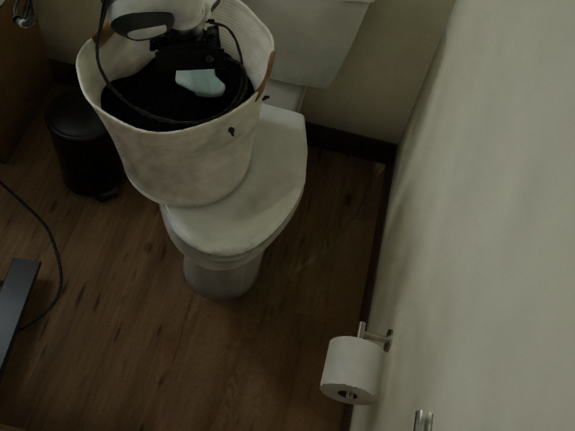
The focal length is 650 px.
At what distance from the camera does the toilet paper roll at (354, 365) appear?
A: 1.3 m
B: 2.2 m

A

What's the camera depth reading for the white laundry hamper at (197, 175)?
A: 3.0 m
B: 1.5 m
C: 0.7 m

B

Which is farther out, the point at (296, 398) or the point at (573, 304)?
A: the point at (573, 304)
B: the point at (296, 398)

B

